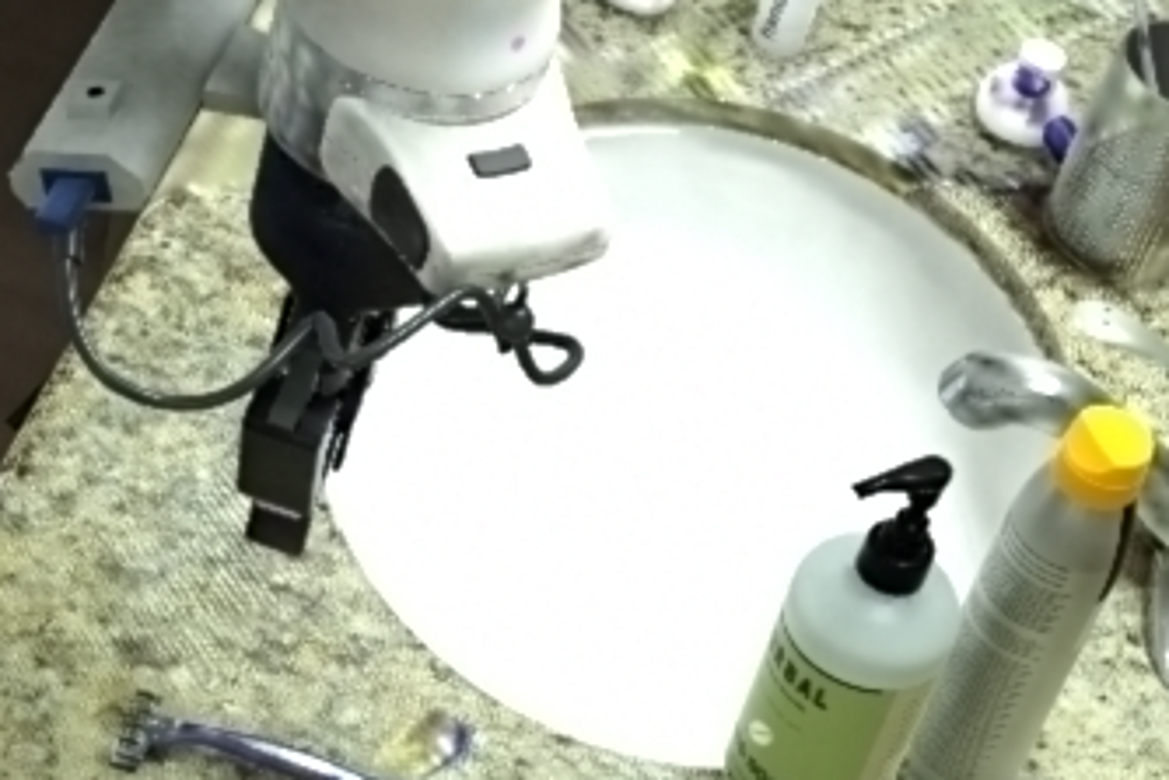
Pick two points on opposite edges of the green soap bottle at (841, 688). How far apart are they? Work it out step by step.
Physical span ≈ 6.7 cm
Edge pixels: (763, 654), (919, 723)
Apparent span = √((919 - 763)² + (723 - 654)²) = 171 px
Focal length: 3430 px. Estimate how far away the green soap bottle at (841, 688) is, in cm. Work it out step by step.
Depth = focal length × physical span / apparent span = 3430 × 6.7 / 171 = 134.4 cm
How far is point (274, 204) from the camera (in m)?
1.108
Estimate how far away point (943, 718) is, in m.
1.390
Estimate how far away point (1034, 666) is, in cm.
135.2
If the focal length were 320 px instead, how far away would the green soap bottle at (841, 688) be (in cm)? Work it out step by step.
Depth = focal length × physical span / apparent span = 320 × 6.7 / 171 = 12.5 cm
